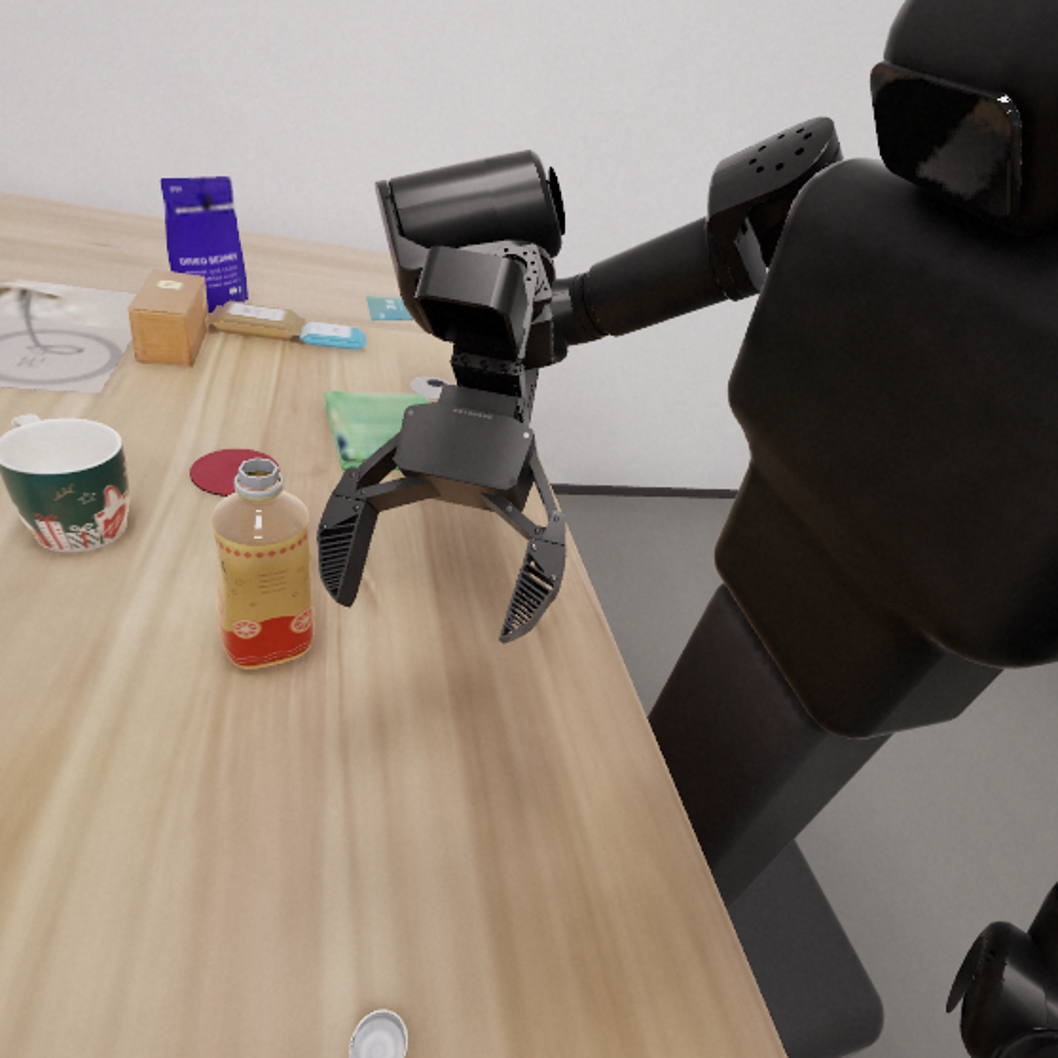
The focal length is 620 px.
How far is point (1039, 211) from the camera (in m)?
0.295
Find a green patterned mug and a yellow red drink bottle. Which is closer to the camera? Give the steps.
Green patterned mug: at (69, 484), depth: about 52.3 cm
Yellow red drink bottle: at (255, 537), depth: about 44.1 cm
Depths: 44.1 < 52.3
Answer: yellow red drink bottle
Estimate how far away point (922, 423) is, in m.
0.362
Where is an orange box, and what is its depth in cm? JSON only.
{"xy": [179, 327], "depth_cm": 83.2}
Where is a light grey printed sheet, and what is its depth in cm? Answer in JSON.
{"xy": [21, 351], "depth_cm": 80.2}
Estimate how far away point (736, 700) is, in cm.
59.2
